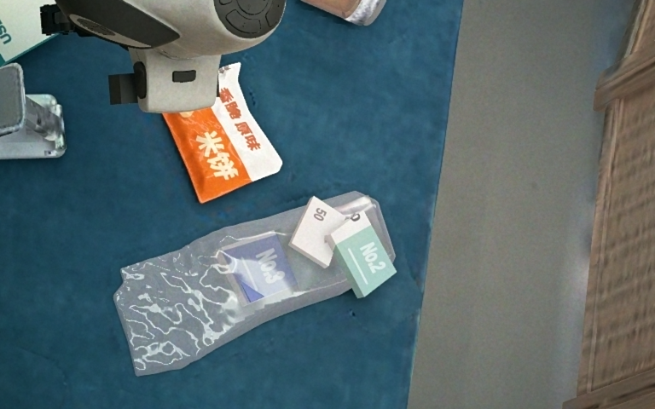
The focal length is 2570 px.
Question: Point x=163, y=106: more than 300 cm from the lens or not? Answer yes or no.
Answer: no

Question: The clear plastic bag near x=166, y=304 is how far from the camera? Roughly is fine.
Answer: 249 cm

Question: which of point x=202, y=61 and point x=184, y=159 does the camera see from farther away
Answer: point x=184, y=159

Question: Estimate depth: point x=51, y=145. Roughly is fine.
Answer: 248 cm

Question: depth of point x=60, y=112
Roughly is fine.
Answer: 248 cm

